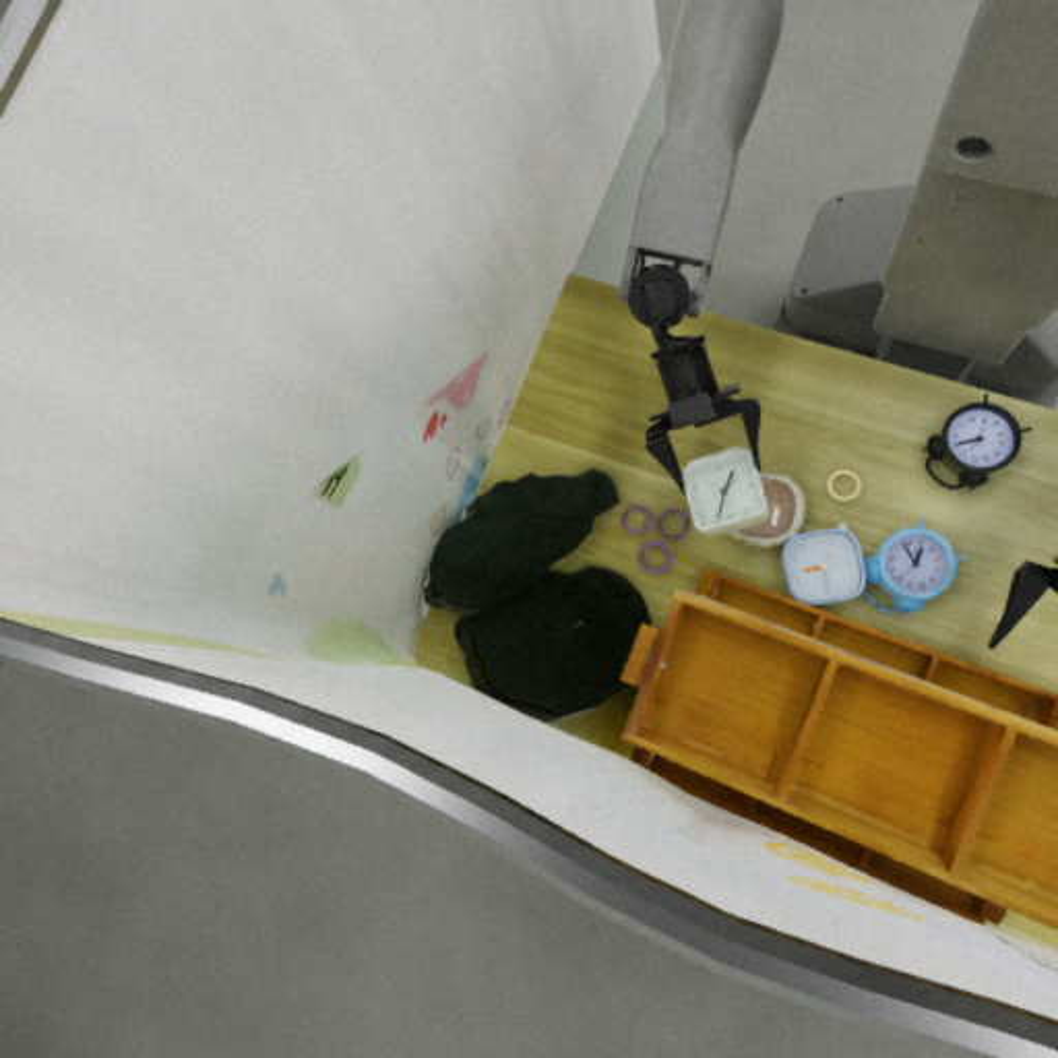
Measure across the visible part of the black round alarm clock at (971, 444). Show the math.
Real span ~ 8.4 cm
Endpoints: (945, 421), (1000, 471)
Span in the image = sqrt((1000 - 945)**2 + (471 - 421)**2) = 74 px
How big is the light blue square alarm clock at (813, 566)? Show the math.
Real span ~ 9.4 cm
Endpoints: (783, 572), (863, 559)
Span in the image = sqrt((863 - 783)**2 + (572 - 559)**2) = 81 px
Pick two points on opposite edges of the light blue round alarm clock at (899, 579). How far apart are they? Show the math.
Real span ~ 11.1 cm
Endpoints: (872, 605), (944, 539)
Span in the image = sqrt((944 - 872)**2 + (605 - 539)**2) = 98 px
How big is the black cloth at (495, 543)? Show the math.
Real span ~ 28.4 cm
Endpoints: (423, 593), (601, 471)
Span in the image = sqrt((601 - 423)**2 + (593 - 471)**2) = 216 px
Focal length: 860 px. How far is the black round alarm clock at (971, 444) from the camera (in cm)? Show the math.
Depth = focal length * real span / span in the image = 860 * 8.4 / 74 = 97.6 cm
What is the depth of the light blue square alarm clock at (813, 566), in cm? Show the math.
Depth = focal length * real span / span in the image = 860 * 9.4 / 81 = 99.8 cm
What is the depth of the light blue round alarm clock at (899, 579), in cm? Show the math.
Depth = focal length * real span / span in the image = 860 * 11.1 / 98 = 97.4 cm
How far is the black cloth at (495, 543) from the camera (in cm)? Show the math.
Depth = focal length * real span / span in the image = 860 * 28.4 / 216 = 113.1 cm
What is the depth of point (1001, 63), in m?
0.57
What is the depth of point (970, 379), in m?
1.53
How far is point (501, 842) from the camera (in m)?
0.28
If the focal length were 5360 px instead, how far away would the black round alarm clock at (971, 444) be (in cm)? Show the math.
Depth = focal length * real span / span in the image = 5360 * 8.4 / 74 = 608.4 cm
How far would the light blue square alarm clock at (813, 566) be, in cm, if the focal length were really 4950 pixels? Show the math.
Depth = focal length * real span / span in the image = 4950 * 9.4 / 81 = 574.4 cm
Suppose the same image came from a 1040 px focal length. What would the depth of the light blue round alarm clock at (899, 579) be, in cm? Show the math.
Depth = focal length * real span / span in the image = 1040 * 11.1 / 98 = 117.8 cm
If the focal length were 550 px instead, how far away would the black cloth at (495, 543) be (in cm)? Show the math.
Depth = focal length * real span / span in the image = 550 * 28.4 / 216 = 72.3 cm
